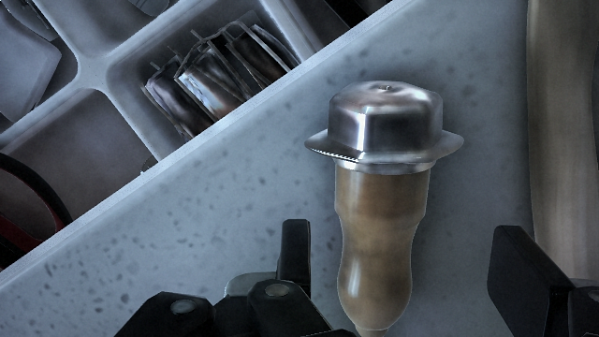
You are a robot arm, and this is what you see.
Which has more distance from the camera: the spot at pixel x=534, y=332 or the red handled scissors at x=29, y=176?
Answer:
the red handled scissors at x=29, y=176
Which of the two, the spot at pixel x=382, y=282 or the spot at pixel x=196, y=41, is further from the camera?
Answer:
the spot at pixel x=196, y=41
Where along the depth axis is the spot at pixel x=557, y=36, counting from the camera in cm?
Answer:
~18.4 centimetres
